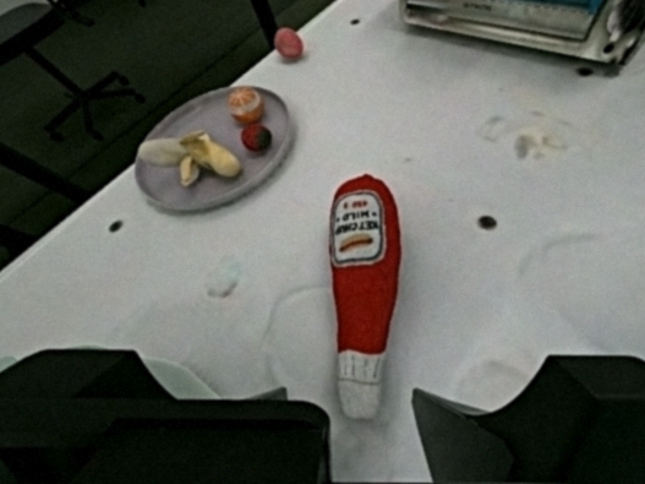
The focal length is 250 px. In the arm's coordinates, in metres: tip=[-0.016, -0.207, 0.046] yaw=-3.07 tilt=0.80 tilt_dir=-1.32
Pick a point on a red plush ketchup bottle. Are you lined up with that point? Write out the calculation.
Red plush ketchup bottle: pixel (367, 304)
Where the gripper would land if it went straight down: (363, 386)
Error right in the image ≈ 0.006 m
Error up in the image ≈ 0.064 m
Image right, in the arm's axes = (cos(yaw), sin(yaw)) = (cos(-3.07), sin(-3.07)) = (-0.997, -0.072)
Image up, in the arm's axes = (-sin(yaw), cos(yaw)) = (0.072, -0.997)
Move = error right · image right + error up · image up = 0.006 · (-0.997, -0.072) + 0.064 · (0.072, -0.997) = (-0.001, -0.064) m
Target = tip + move = (-0.016, -0.207) + (-0.001, -0.064) = (-0.017, -0.271) m
Length of the move = √((-0.001)² + (-0.064)²) = 0.064 m
Lined up (within 0.02 m)? 0.064 ≥ 0.02, so no
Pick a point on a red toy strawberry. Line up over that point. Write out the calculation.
Red toy strawberry: pixel (251, 135)
Where the gripper would land if it went straight down: (363, 386)
Error right in the image ≈ -0.171 m
Error up in the image ≈ 0.326 m
Image right, in the arm's axes = (cos(yaw), sin(yaw)) = (cos(-3.07), sin(-3.07)) = (-0.997, -0.072)
Image up, in the arm's axes = (-sin(yaw), cos(yaw)) = (0.072, -0.997)
Move = error right · image right + error up · image up = -0.171 · (-0.997, -0.072) + 0.326 · (0.072, -0.997) = (0.194, -0.313) m
Target = tip + move = (-0.016, -0.207) + (0.194, -0.313) = (0.178, -0.520) m
Length of the move = √(0.194² + (-0.313)²) = 0.368 m
Lined up before the move (within 0.02 m)? 0.368 ≥ 0.02, so no
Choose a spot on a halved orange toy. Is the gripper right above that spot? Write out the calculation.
Halved orange toy: pixel (245, 110)
Where the gripper would land if it went straight down: (363, 386)
Error right in the image ≈ -0.198 m
Error up in the image ≈ 0.392 m
Image right, in the arm's axes = (cos(yaw), sin(yaw)) = (cos(-3.07), sin(-3.07)) = (-0.997, -0.072)
Image up, in the arm's axes = (-sin(yaw), cos(yaw)) = (0.072, -0.997)
Move = error right · image right + error up · image up = -0.198 · (-0.997, -0.072) + 0.392 · (0.072, -0.997) = (0.226, -0.377) m
Target = tip + move = (-0.016, -0.207) + (0.226, -0.377) = (0.210, -0.584) m
Length of the move = √(0.226² + (-0.377)²) = 0.440 m
Lined up (within 0.02 m)? 0.440 ≥ 0.02, so no
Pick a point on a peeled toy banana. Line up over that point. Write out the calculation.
Peeled toy banana: pixel (222, 162)
Where the gripper would land if it went straight down: (363, 386)
Error right in the image ≈ -0.205 m
Error up in the image ≈ 0.275 m
Image right, in the arm's axes = (cos(yaw), sin(yaw)) = (cos(-3.07), sin(-3.07)) = (-0.997, -0.072)
Image up, in the arm's axes = (-sin(yaw), cos(yaw)) = (0.072, -0.997)
Move = error right · image right + error up · image up = -0.205 · (-0.997, -0.072) + 0.275 · (0.072, -0.997) = (0.224, -0.259) m
Target = tip + move = (-0.016, -0.207) + (0.224, -0.259) = (0.208, -0.466) m
Length of the move = √(0.224² + (-0.259)²) = 0.342 m
Lined up before the move (within 0.02 m)? 0.342 ≥ 0.02, so no
